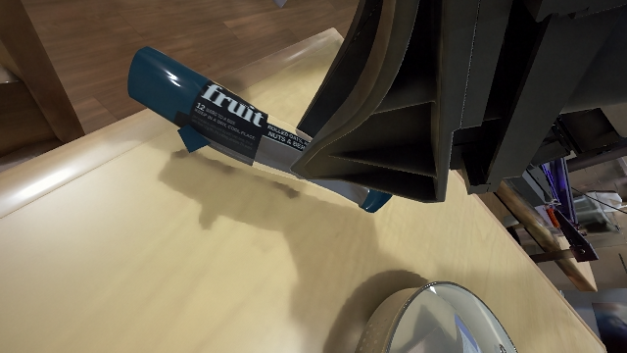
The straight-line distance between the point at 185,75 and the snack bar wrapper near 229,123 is 1.2 inches.
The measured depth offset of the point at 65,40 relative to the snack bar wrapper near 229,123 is 29.3 inches.
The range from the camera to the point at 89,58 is 35.0 inches.
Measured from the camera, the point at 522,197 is 18.2 inches away.
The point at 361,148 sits 4.4 inches from the camera.
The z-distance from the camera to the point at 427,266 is 10.5 inches.
